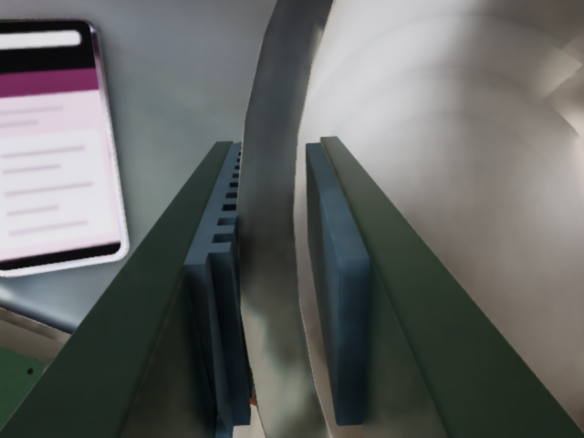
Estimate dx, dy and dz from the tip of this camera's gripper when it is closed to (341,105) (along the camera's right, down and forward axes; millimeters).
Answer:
(18, -30, 40)

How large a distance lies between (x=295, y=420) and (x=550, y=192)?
138 mm

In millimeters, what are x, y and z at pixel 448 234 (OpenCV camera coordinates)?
(52, 5, 132)

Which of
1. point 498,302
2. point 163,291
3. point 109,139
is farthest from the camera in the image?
point 109,139

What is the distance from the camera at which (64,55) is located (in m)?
0.258

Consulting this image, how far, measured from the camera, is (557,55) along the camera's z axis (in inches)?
5.21

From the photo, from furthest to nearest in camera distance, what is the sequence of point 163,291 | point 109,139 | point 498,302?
1. point 109,139
2. point 498,302
3. point 163,291

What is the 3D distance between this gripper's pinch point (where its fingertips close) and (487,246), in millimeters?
86

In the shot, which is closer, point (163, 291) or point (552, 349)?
point (163, 291)

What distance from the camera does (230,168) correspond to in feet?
0.206

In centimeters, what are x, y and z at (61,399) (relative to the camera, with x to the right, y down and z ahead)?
(-1.3, 1.0, 2.3)

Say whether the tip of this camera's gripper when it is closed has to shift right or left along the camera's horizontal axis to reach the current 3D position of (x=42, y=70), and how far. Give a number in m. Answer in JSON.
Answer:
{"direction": "left", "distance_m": 0.155}

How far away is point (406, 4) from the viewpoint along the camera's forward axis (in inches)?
4.20

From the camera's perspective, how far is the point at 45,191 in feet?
0.794

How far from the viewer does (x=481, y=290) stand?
13.2 cm

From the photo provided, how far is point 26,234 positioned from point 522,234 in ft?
0.837

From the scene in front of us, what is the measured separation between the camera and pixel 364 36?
108 mm

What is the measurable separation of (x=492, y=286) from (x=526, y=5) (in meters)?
0.087

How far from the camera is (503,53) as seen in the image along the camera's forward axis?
0.440ft

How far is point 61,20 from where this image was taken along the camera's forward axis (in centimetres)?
26.1

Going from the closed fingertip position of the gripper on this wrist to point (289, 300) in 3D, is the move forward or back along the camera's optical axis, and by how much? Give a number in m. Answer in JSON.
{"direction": "back", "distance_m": 0.036}

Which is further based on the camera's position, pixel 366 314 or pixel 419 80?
pixel 419 80

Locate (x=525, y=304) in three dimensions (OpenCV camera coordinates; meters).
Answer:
(0.078, 0.029, 0.134)

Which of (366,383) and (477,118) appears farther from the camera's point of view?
(477,118)

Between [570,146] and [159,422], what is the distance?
6.50 inches

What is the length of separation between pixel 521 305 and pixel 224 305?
12.6 centimetres

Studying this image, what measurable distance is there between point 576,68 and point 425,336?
14.9cm
